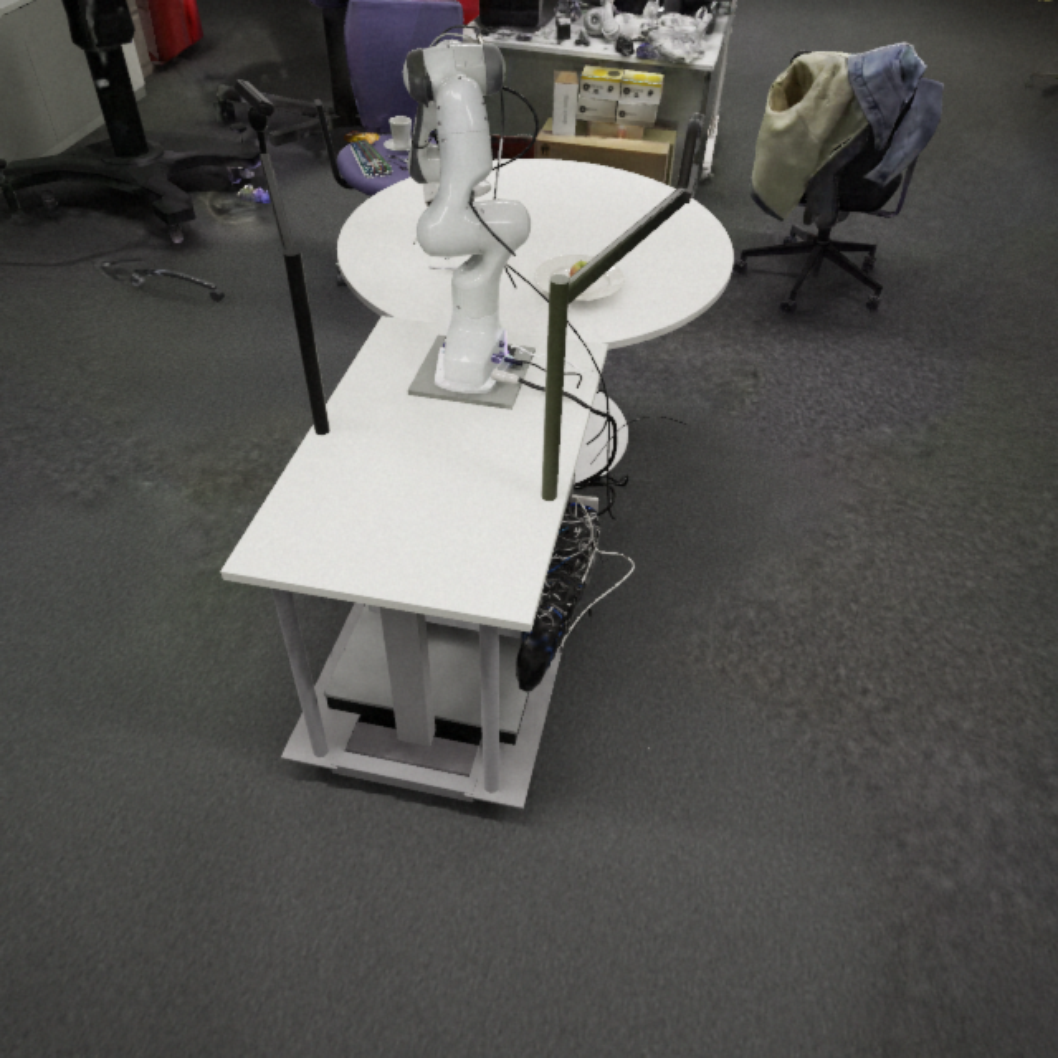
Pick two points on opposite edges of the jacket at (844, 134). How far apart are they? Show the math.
Actual size ≈ 57.1 cm
Edges: (782, 72), (890, 180)
Size in pixels = √((890 − 782)² + (180 − 72)²) = 153 px
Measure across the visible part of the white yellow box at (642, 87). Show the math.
Actual size ≈ 18.3 cm
Edges: (621, 85), (662, 89)
Size in pixels = √((662 − 621)² + (89 − 85)²) = 41 px
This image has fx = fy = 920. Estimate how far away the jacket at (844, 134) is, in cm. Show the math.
Distance = focal length × actual size ÷ size in pixels = 920 × 57.1 ÷ 153 = 343.3 cm
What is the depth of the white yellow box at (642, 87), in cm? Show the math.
Distance = focal length × actual size ÷ size in pixels = 920 × 18.3 ÷ 41 = 410.6 cm
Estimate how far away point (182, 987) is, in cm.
194.5
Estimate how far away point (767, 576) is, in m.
2.832
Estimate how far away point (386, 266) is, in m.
2.680
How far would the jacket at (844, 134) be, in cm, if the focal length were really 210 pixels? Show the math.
Distance = focal length × actual size ÷ size in pixels = 210 × 57.1 ÷ 153 = 78.4 cm
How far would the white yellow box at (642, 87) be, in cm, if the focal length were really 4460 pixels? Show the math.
Distance = focal length × actual size ÷ size in pixels = 4460 × 18.3 ÷ 41 = 1990.7 cm
